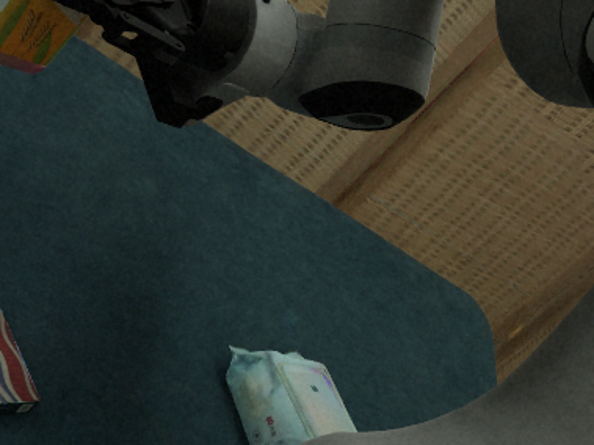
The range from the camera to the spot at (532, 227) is 2.2 m.
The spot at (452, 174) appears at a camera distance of 2.0 m.
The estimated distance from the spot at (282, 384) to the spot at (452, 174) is 0.9 m.
